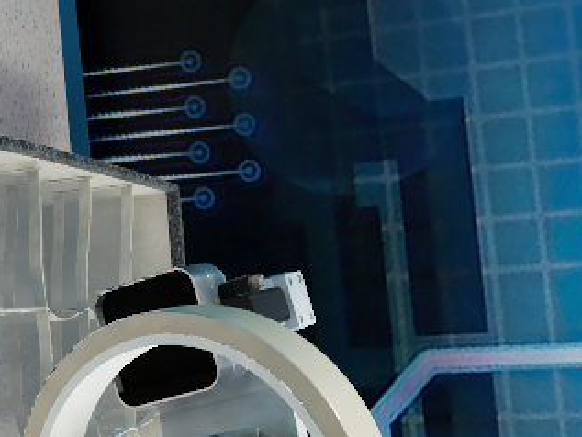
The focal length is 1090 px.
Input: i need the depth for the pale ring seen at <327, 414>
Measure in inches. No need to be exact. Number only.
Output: 9
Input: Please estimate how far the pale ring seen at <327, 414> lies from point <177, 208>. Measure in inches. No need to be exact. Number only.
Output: 20
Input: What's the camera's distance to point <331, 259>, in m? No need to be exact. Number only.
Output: 0.85
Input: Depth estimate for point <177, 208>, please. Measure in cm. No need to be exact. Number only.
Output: 75
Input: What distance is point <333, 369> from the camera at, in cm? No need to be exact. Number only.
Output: 25
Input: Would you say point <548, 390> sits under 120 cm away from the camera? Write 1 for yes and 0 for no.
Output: 1
